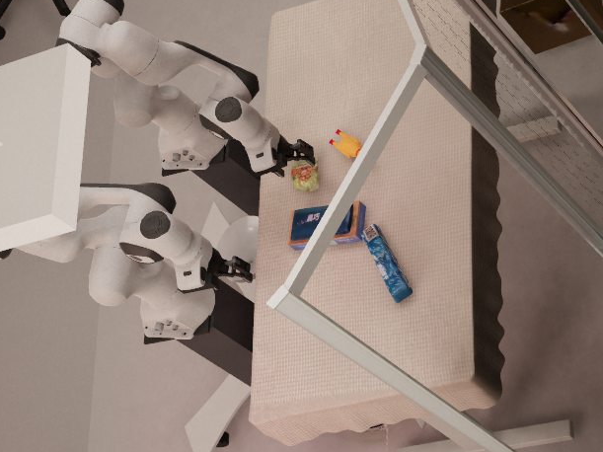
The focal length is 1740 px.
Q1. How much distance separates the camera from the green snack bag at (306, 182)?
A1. Estimated at 449 cm.

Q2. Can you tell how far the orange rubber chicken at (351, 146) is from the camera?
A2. Roughly 444 cm.

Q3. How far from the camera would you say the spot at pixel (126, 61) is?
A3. The depth is 416 cm.

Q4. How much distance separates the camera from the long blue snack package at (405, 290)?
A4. That's 418 cm.

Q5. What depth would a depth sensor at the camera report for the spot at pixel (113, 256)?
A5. It's 424 cm away.

